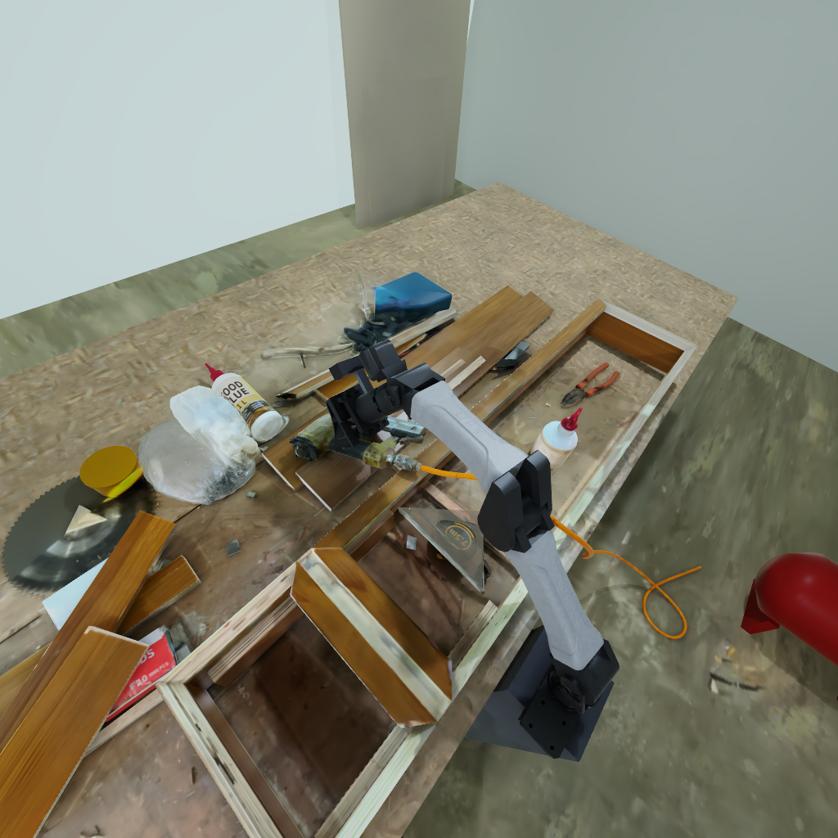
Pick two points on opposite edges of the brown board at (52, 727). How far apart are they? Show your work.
Real span ≈ 9.3 cm
Edges: (28, 713), (88, 749)
Span in pixels = √((88 - 28)² + (749 - 713)²) = 70 px
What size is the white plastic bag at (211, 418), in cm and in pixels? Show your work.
Real span ≈ 18.5 cm
Edges: (184, 391), (252, 458)
Span in pixels = √((252 - 184)² + (458 - 391)²) = 95 px
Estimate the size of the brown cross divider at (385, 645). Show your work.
Real span ≈ 30.1 cm
Edges: (307, 552), (442, 714)
Span in pixels = √((442 - 307)² + (714 - 552)²) = 211 px
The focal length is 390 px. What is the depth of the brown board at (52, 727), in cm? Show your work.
Distance = focal length × real span / span in pixels = 390 × 9.3 / 70 = 51.8 cm
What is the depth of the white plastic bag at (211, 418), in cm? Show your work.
Distance = focal length × real span / span in pixels = 390 × 18.5 / 95 = 75.9 cm
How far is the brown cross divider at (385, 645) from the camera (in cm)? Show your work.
Distance = focal length × real span / span in pixels = 390 × 30.1 / 211 = 55.6 cm
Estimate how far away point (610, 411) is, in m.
1.090
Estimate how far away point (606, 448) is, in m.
1.005
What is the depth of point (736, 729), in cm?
135.3
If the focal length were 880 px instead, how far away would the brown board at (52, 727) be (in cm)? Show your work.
Distance = focal length × real span / span in pixels = 880 × 9.3 / 70 = 116.9 cm
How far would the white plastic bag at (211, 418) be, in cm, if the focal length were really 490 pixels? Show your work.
Distance = focal length × real span / span in pixels = 490 × 18.5 / 95 = 95.4 cm
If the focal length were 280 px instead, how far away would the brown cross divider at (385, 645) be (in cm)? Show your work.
Distance = focal length × real span / span in pixels = 280 × 30.1 / 211 = 39.9 cm
